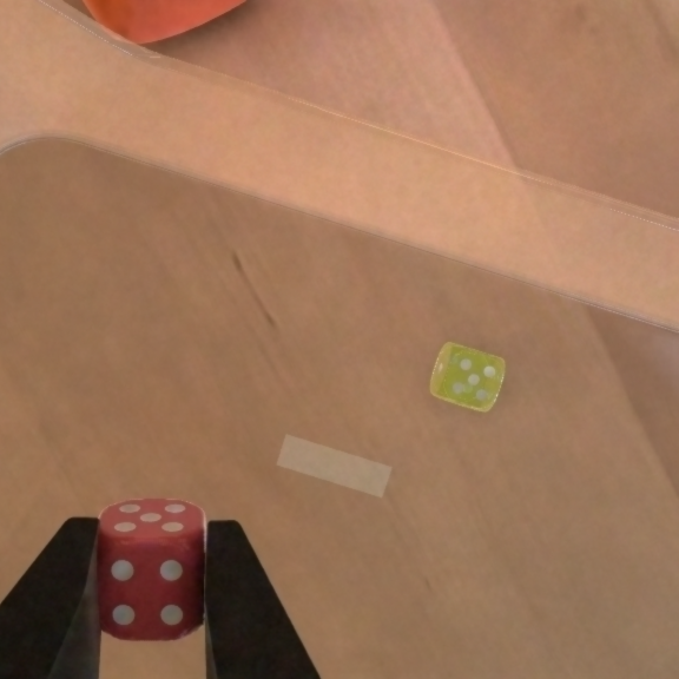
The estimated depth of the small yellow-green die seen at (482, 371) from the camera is 22.7 cm.
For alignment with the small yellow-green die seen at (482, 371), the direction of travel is right.
